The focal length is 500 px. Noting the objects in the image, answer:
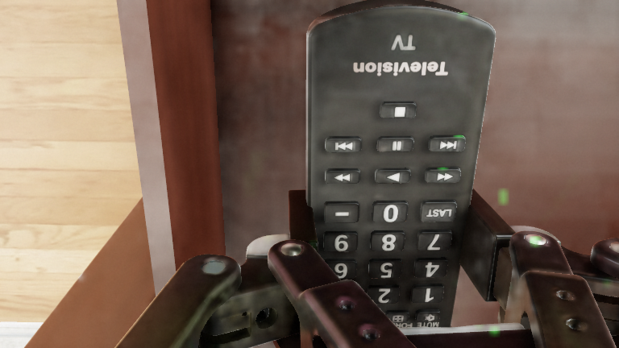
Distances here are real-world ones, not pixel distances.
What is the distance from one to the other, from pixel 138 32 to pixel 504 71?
150 millimetres

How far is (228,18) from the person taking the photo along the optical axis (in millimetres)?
207

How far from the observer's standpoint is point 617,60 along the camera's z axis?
0.682 ft

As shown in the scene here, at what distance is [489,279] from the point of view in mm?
137

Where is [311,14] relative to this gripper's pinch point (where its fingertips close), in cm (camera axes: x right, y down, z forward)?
(-2.2, -7.8, 3.4)

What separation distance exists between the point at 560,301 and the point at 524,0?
146 millimetres

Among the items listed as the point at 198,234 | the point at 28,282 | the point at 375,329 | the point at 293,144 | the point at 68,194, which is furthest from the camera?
the point at 28,282

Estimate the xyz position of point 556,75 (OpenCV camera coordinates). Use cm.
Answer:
(10.5, -4.2, 21.1)

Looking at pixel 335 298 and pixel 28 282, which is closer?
pixel 335 298

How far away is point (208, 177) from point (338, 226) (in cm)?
7.9

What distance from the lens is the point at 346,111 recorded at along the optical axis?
135mm

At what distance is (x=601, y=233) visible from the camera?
24.0 cm

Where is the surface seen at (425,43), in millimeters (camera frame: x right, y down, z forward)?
(30, -34, 127)

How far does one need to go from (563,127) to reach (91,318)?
214 millimetres

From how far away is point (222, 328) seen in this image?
0.376 feet

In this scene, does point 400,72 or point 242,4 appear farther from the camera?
point 242,4

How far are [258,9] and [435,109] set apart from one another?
0.335ft

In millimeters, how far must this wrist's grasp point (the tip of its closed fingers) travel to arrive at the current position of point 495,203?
92

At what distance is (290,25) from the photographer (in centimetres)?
20.7

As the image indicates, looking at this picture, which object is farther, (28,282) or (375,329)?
(28,282)

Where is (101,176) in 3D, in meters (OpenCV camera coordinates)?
(-0.347, 0.005, 0.833)

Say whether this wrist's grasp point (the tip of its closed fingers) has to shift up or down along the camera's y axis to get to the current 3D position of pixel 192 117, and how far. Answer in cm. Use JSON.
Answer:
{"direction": "up", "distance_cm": 3.3}

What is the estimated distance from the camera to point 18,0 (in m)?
0.725

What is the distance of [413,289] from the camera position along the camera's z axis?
162 mm

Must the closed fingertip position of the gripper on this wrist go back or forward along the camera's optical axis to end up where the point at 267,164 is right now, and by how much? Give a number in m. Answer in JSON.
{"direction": "forward", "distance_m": 0.061}

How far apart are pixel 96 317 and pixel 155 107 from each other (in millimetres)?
99

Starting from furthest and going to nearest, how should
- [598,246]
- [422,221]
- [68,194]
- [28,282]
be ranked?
[28,282] → [68,194] → [422,221] → [598,246]
